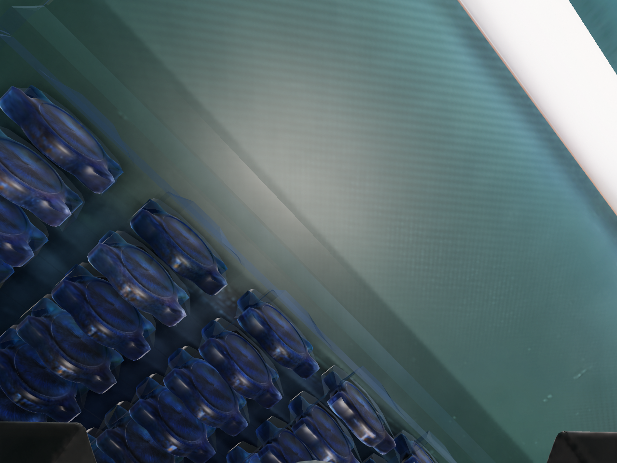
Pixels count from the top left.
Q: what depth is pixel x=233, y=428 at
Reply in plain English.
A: I'd say 22.2 cm.
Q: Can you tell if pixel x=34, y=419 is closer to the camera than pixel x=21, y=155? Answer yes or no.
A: no
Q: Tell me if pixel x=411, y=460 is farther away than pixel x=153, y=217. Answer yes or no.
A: yes
